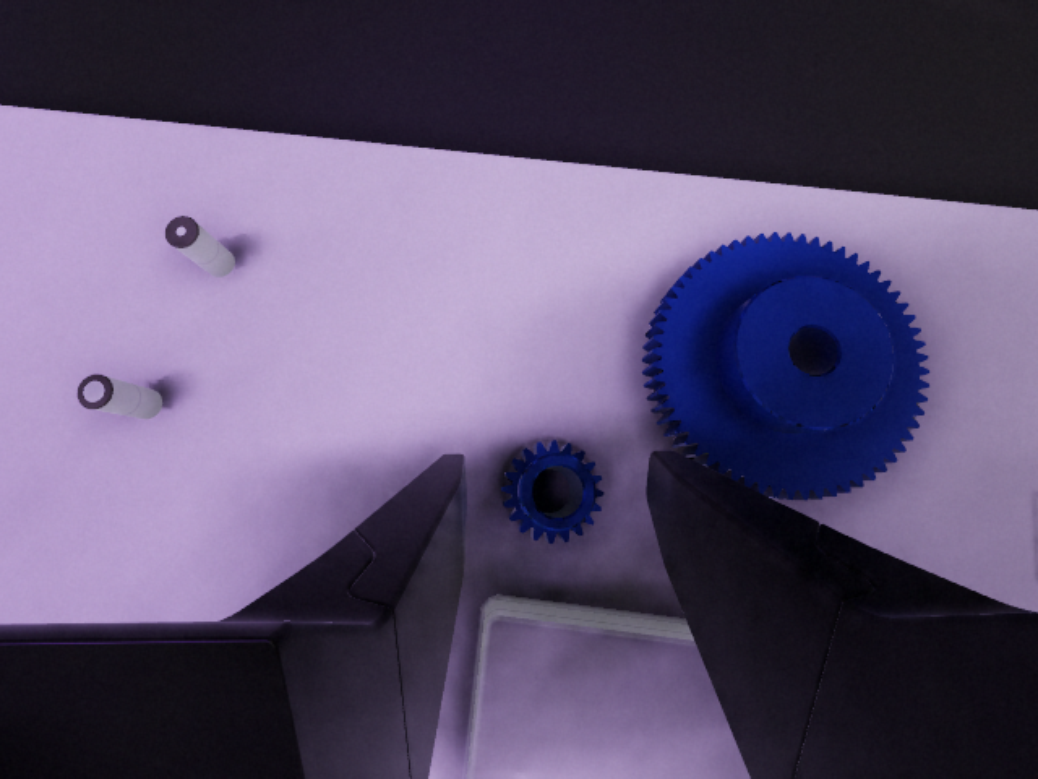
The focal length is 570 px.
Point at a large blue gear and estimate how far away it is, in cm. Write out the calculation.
Position in the image: (753, 369)
Opposite edges: (660, 301), (919, 427)
Span in the image = √((919 − 660)² + (427 − 301)²) = 288 px
Physical span ≈ 6.3 cm
Depth = focal length × physical span / span in the image = 570 × 6.3 / 288 = 12.5 cm
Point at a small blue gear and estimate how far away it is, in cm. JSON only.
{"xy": [558, 458], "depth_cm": 11.5}
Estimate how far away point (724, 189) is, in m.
0.15
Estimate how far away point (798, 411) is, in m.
0.12
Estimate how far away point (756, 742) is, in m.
0.07
